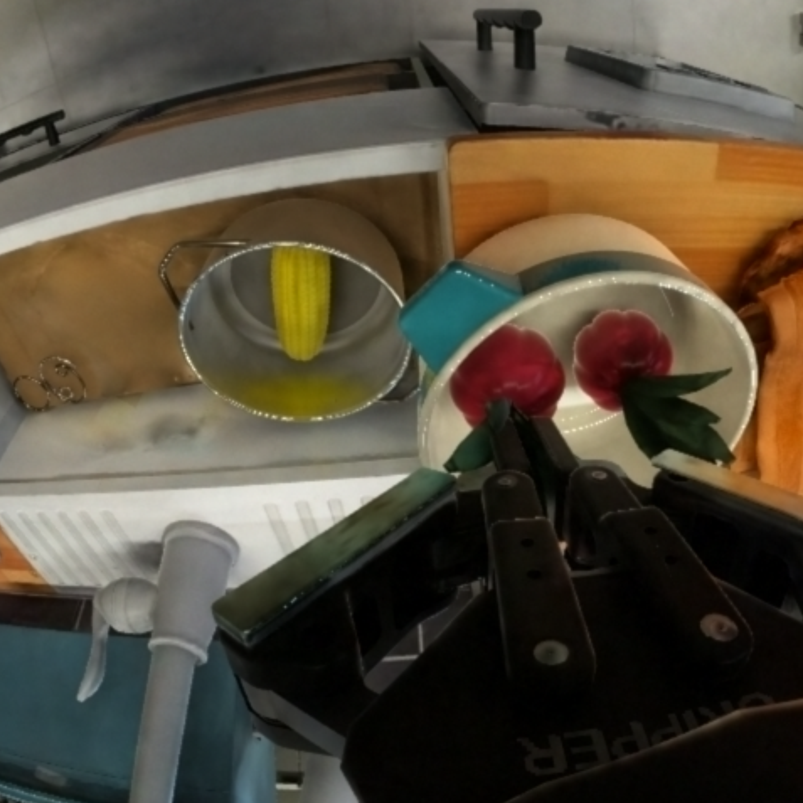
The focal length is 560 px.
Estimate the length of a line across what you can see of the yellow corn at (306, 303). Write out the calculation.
Actual size ~ 3.0 cm
Edges: (274, 303), (328, 303)
Size in the image = 328 - 274 = 54 px
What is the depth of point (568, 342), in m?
0.229
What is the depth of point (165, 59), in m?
0.587
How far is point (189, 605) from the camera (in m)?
0.271
